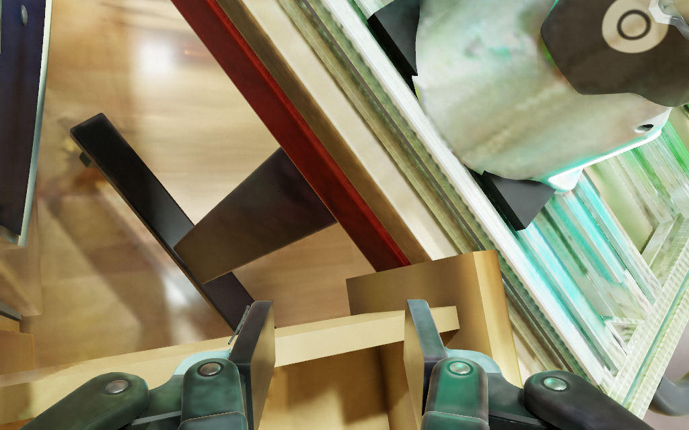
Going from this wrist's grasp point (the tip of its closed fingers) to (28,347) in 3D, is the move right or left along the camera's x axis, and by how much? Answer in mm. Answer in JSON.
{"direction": "left", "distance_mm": 396}

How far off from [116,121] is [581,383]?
1066 mm

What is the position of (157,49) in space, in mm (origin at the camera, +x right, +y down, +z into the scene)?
(-401, -356, 1090)

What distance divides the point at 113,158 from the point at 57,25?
36.3cm

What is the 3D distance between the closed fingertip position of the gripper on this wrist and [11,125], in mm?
160

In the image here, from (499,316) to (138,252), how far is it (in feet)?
2.857

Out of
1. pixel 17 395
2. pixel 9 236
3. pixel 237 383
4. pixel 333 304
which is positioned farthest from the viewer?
pixel 333 304

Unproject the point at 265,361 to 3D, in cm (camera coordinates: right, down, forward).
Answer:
(-2.2, 4.0, 14.0)

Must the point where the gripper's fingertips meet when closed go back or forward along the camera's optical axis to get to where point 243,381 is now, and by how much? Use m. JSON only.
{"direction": "back", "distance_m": 0.040}

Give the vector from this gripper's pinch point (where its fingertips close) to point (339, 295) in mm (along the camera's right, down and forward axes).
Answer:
(-10, 150, 1014)

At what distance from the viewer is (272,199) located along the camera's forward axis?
49.2 cm

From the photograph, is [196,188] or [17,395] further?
[196,188]

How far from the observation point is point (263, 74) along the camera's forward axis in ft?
1.144

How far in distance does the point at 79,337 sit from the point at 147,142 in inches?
15.57

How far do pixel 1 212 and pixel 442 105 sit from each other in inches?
9.22

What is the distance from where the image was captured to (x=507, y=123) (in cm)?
29.5

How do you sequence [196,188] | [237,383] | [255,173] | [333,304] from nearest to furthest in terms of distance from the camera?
[237,383] < [255,173] < [196,188] < [333,304]

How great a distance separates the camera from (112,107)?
1.019m

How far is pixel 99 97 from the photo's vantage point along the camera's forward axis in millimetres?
1012

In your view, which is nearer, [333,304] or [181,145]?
[181,145]

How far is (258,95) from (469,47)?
15.4 centimetres

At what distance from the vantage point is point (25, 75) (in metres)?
0.222

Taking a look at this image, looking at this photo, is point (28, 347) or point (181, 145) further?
point (181, 145)

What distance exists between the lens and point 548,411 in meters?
0.100

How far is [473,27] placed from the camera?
289 mm

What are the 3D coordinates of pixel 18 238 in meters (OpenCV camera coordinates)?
(-0.141, 0.010, 0.220)

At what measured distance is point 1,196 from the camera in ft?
0.644
